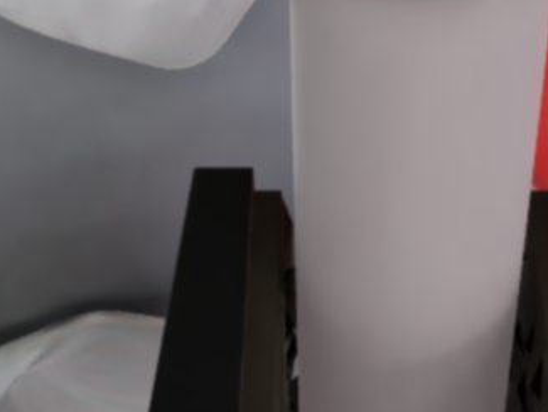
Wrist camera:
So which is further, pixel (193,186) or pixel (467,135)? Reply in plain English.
Checking pixel (193,186) against pixel (467,135), the farther from the camera turns out to be pixel (193,186).

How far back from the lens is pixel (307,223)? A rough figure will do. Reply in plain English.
The estimated depth of pixel (307,223) from the camera is 10 centimeters.

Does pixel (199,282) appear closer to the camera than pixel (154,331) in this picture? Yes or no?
yes

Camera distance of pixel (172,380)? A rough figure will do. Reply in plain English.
The depth of pixel (172,380) is 9 centimeters.

